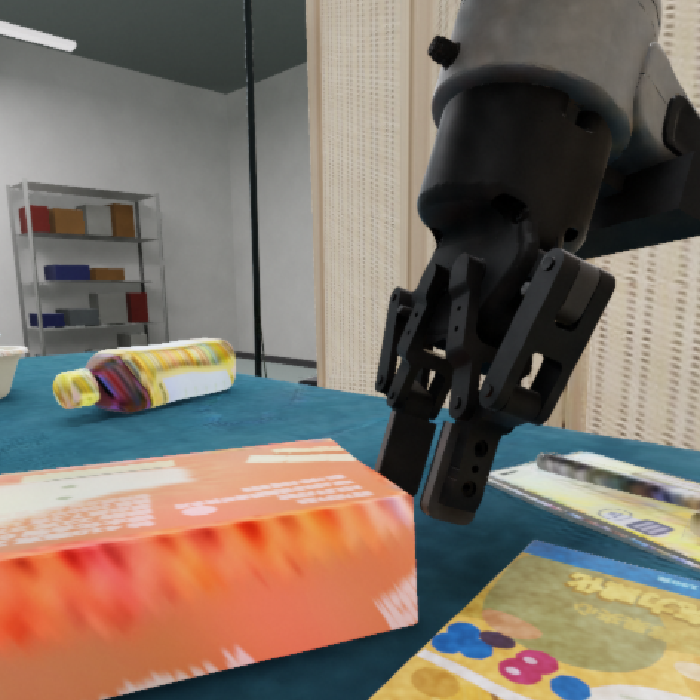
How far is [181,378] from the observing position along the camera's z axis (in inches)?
24.22

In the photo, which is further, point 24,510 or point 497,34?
point 497,34

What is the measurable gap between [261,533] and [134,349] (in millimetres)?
442

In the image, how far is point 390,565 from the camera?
200mm

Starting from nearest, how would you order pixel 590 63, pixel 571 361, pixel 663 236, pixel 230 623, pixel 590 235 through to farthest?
pixel 230 623 → pixel 571 361 → pixel 590 63 → pixel 663 236 → pixel 590 235

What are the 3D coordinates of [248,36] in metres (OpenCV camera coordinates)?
(-0.228, -0.703, 1.389)

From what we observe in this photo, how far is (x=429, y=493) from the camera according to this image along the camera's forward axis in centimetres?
22.2

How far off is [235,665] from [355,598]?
0.04 meters

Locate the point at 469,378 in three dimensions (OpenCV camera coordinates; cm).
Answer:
(4.5, 1.1, 22.1)

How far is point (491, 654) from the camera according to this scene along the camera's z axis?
14.5 cm

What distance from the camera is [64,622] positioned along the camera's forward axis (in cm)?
16.3

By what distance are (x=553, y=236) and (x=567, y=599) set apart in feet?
0.44

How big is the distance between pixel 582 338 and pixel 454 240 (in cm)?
8.9

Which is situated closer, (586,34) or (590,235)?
(586,34)

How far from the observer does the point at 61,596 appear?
16.3cm

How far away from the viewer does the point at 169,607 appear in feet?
0.57

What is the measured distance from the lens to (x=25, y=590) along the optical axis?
16.0cm
